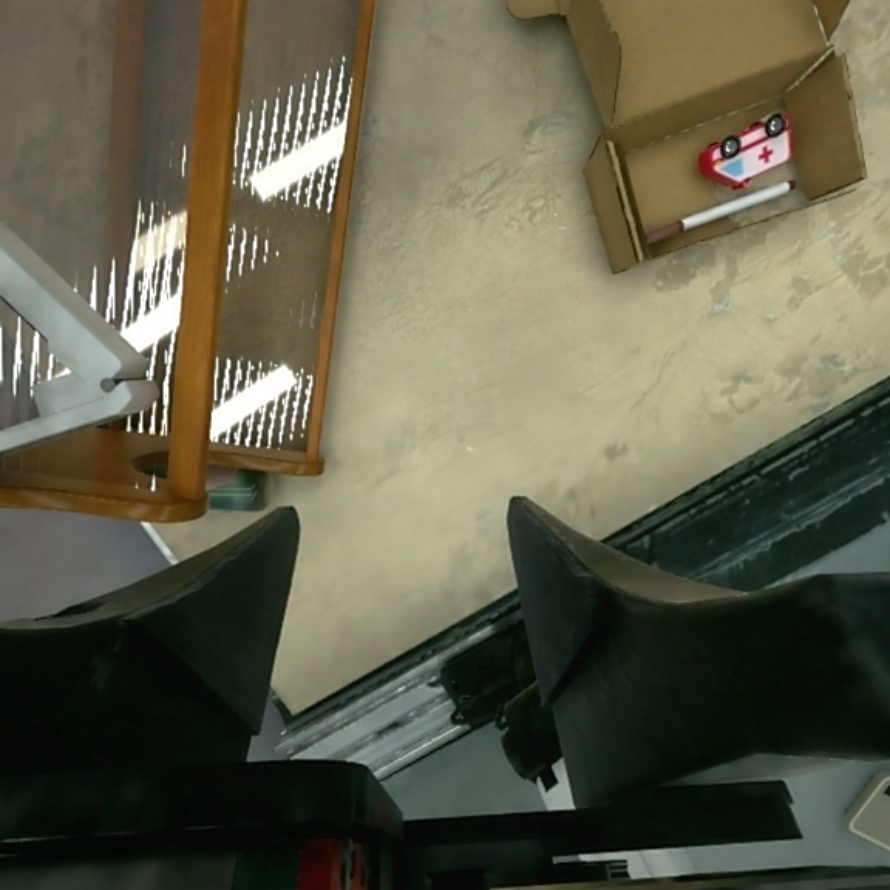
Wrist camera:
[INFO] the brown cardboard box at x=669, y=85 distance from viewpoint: 13.9 inches
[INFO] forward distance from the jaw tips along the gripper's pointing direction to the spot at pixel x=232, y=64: 8.5 inches
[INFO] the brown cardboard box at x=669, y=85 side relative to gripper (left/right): right
